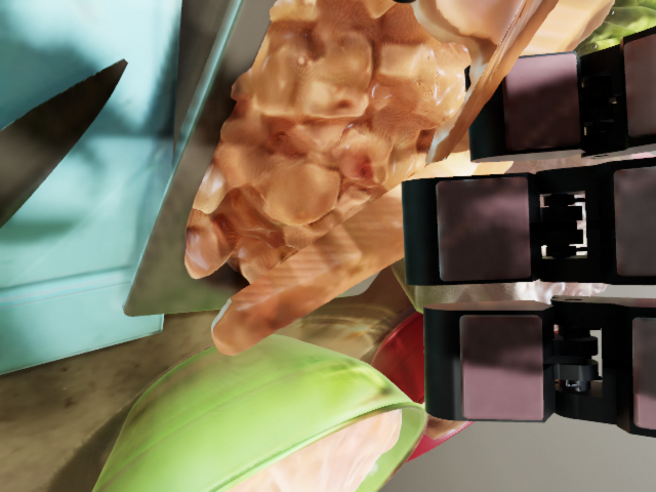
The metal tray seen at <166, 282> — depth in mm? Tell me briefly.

257 mm, roughly.

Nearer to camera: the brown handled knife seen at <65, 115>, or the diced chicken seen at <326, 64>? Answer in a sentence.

I'd say the diced chicken.

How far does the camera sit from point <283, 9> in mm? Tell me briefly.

About 178 mm from the camera.

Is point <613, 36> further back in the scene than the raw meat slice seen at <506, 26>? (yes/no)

Yes

